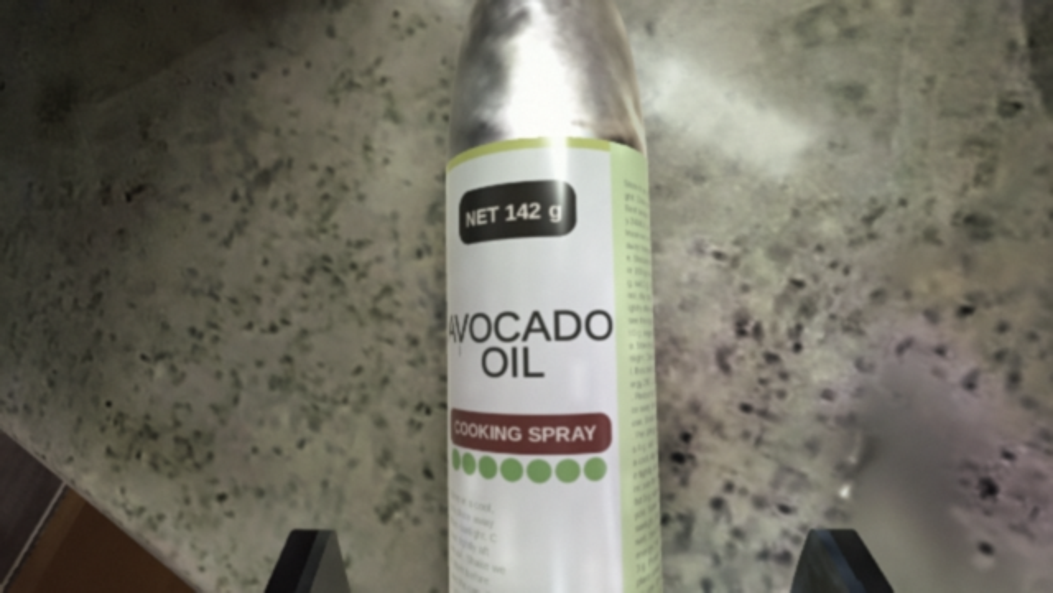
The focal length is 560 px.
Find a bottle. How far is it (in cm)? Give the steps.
Position in the image: (520, 262)
Edges: (447, 298), (653, 295)
Size in pixels = √((653 − 447)² + (298 − 295)²) = 206 px
Actual size ≈ 4.8 cm
Depth = focal length × actual size ÷ size in pixels = 560 × 4.8 ÷ 206 = 13.0 cm
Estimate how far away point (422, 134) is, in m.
0.183
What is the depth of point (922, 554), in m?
0.151
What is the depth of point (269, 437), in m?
0.185
